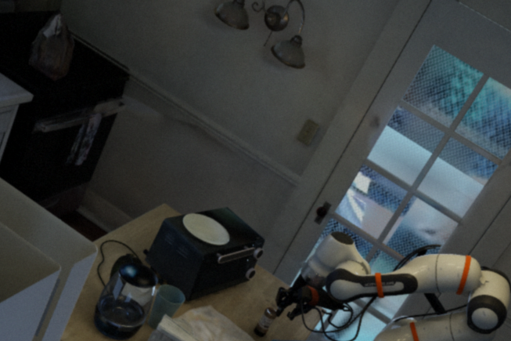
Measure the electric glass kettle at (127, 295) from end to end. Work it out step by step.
Real span: about 23.1 cm
Edges: (110, 335), (142, 264)
Span in pixels = sqrt((142 - 110)^2 + (335 - 264)^2) = 78 px
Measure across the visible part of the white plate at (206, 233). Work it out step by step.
Real span: about 17.3 cm
Edges: (183, 218), (228, 240)
Span in pixels = sqrt((228 - 183)^2 + (240 - 218)^2) = 50 px
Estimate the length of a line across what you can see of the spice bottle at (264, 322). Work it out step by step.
Real span: about 9.0 cm
Edges: (260, 331), (273, 308)
Span in pixels = sqrt((273 - 260)^2 + (331 - 308)^2) = 26 px
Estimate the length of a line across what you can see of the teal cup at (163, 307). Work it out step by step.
Real span: about 7.6 cm
Edges: (153, 304), (176, 311)
Span in pixels = sqrt((176 - 153)^2 + (311 - 304)^2) = 24 px
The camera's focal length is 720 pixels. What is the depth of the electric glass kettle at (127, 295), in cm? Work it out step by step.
Depth = focal length * real span / span in pixels = 720 * 23.1 / 78 = 213.2 cm
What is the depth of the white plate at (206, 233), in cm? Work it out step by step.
Depth = focal length * real span / span in pixels = 720 * 17.3 / 50 = 249.1 cm
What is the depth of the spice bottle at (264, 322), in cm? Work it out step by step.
Depth = focal length * real span / span in pixels = 720 * 9.0 / 26 = 249.2 cm
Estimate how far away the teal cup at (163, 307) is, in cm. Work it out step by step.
Depth = focal length * real span / span in pixels = 720 * 7.6 / 24 = 228.0 cm
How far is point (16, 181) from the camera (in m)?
3.43
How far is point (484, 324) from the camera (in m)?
1.92
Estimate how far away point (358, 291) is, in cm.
201.9
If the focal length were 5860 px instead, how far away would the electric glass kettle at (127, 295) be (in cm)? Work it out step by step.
Depth = focal length * real span / span in pixels = 5860 * 23.1 / 78 = 1735.5 cm
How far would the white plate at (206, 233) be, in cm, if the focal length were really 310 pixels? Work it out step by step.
Depth = focal length * real span / span in pixels = 310 * 17.3 / 50 = 107.3 cm
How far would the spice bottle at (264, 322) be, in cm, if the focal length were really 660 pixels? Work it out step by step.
Depth = focal length * real span / span in pixels = 660 * 9.0 / 26 = 228.5 cm
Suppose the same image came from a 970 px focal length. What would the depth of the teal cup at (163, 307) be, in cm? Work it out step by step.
Depth = focal length * real span / span in pixels = 970 * 7.6 / 24 = 307.2 cm
